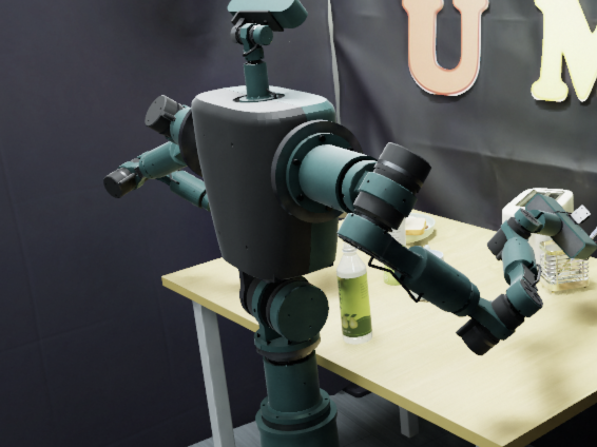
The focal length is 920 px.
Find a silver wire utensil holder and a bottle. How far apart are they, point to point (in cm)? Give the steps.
Silver wire utensil holder: at (571, 282), depth ~ 208.0 cm
Bottle: at (357, 272), depth ~ 185.2 cm
Difference in the image plane ~ 47.3 cm
Depth difference = 208.0 - 185.2 = 22.8 cm
Distance = sqrt(difference in the image plane**2 + depth difference**2) = sqrt(47.3**2 + 22.8**2) = 52.5 cm
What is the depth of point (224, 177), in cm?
159.6
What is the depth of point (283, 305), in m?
1.64
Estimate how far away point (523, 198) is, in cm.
224.4
